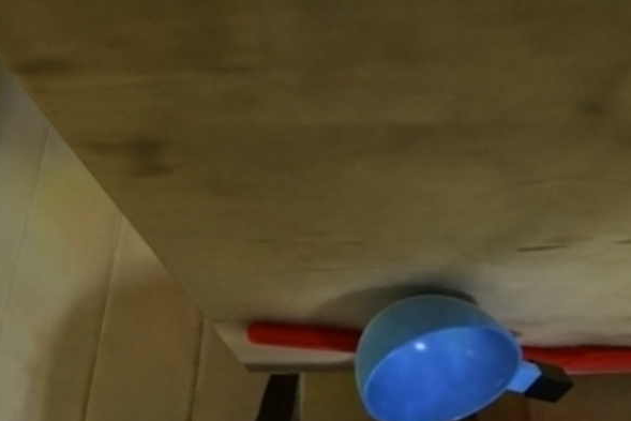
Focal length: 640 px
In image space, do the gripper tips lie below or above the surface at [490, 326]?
Below.
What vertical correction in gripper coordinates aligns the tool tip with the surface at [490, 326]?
Down 13 mm.
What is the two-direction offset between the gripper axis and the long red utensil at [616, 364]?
Right 124 mm / down 70 mm.
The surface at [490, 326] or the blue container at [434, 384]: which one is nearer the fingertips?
The surface at [490, 326].
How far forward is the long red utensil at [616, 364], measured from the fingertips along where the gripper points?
186 mm.
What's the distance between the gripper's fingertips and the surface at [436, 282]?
111 mm.
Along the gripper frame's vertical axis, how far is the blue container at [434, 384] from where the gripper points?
Down 57 mm.
